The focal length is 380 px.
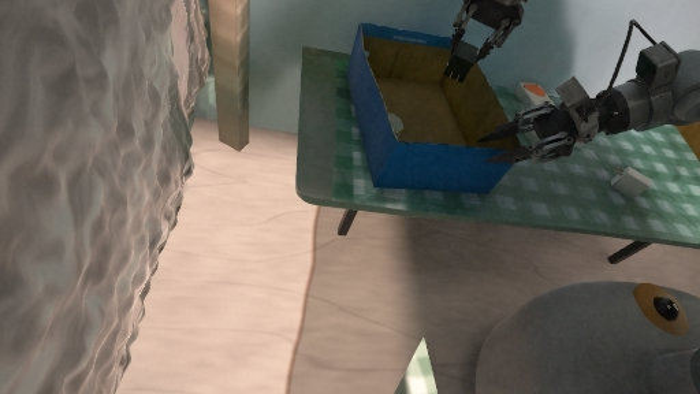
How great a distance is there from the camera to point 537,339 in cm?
59.5

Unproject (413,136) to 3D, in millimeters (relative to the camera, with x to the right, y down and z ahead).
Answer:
(125, -119, 754)

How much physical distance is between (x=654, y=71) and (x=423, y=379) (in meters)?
0.633

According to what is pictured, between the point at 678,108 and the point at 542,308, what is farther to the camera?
the point at 542,308

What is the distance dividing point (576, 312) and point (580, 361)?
0.083 meters

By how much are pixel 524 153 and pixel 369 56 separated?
0.381m

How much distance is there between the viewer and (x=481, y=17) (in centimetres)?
57.8

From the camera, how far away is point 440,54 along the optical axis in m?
0.816

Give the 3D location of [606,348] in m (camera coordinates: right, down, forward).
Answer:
(0.388, 0.228, 0.582)

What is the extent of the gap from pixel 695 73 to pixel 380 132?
43.4cm

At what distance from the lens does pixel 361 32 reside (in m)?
0.712

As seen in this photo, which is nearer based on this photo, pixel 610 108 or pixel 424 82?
pixel 610 108

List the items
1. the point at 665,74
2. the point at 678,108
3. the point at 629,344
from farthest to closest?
the point at 629,344 → the point at 678,108 → the point at 665,74

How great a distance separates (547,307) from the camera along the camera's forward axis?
63.5cm

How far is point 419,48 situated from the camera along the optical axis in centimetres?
79.6

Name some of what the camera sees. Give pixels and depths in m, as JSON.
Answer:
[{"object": "white charger", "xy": [628, 185], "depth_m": 0.801}, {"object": "black charger", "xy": [464, 56], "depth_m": 0.634}]

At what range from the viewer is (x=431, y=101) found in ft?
2.744

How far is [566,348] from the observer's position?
57.3 cm
